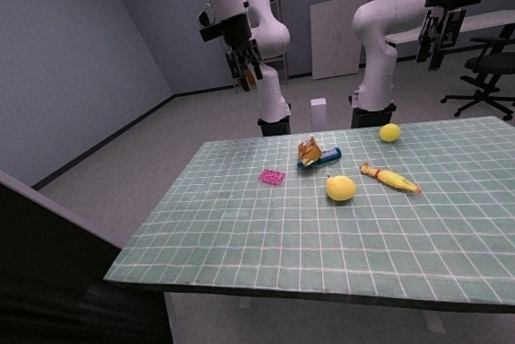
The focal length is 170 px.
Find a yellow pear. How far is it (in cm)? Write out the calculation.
Pixel: (336, 186)
Edge pixels: (340, 176), (340, 200)
Apparent span = 200 - 176 = 24 px
Physical span ≈ 6.4 cm
Depth = focal length · physical span / apparent span = 170 · 6.4 / 24 = 45.3 cm
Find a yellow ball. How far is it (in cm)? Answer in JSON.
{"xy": [393, 130], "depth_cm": 59.4}
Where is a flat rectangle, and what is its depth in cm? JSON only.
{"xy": [269, 173], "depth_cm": 61.4}
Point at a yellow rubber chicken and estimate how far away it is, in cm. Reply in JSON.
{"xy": [399, 183], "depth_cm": 46.4}
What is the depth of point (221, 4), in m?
0.38
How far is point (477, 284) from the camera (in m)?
0.31
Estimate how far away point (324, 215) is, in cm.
46.1
